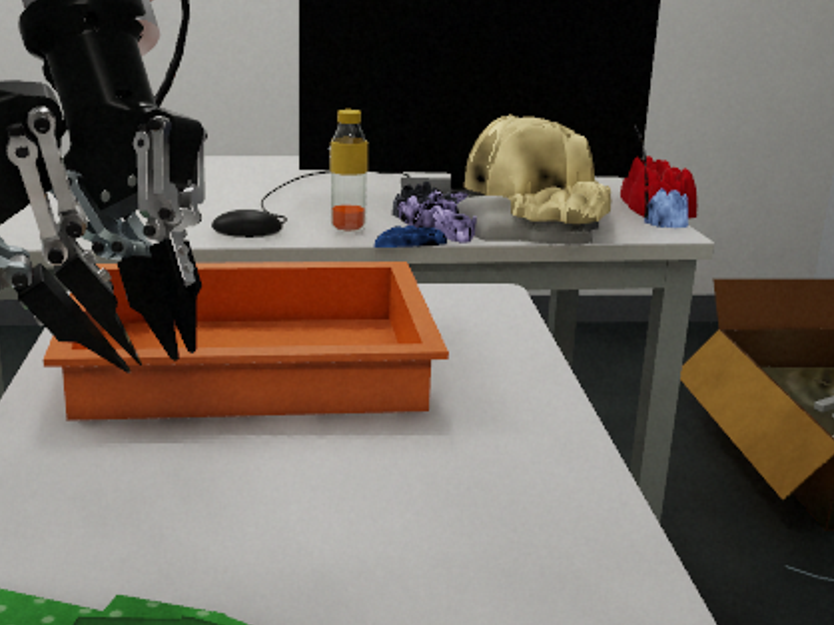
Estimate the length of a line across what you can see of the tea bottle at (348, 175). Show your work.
Real size ≈ 17.4 cm
Endpoints: (348, 110), (348, 233)
Apparent size = 233 − 110 = 123 px
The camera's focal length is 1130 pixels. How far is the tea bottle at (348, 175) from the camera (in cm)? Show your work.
Depth = focal length × real size / apparent size = 1130 × 17.4 / 123 = 159.9 cm
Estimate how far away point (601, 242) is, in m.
1.647
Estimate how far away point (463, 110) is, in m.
1.810
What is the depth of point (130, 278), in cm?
60.8
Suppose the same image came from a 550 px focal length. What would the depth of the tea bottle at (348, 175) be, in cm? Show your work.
Depth = focal length × real size / apparent size = 550 × 17.4 / 123 = 77.8 cm
